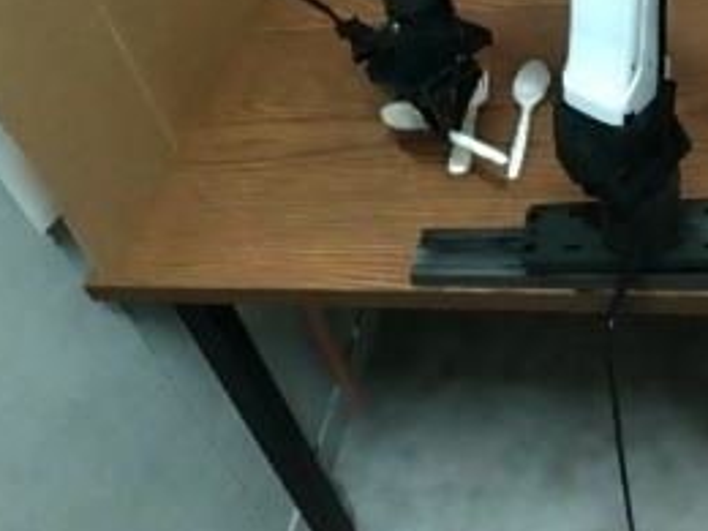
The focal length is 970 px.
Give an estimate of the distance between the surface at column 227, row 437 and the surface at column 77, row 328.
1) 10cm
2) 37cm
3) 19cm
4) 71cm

2

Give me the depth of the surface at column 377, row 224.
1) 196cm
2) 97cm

2

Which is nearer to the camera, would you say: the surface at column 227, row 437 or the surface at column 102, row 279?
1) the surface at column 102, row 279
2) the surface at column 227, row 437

1

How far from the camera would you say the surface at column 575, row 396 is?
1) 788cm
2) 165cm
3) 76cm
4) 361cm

2

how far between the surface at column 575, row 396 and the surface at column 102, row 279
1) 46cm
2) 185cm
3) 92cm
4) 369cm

3

